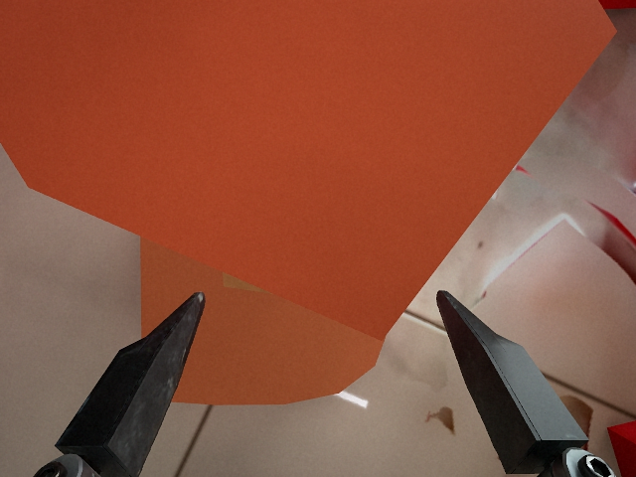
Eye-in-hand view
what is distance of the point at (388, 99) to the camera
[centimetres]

12.6 centimetres

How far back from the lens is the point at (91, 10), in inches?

5.1 inches

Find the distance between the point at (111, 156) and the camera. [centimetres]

12.3 centimetres

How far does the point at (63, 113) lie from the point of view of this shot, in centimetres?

12.5 centimetres

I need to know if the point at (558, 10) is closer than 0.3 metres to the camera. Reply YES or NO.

YES

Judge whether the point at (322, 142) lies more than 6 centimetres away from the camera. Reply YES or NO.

YES

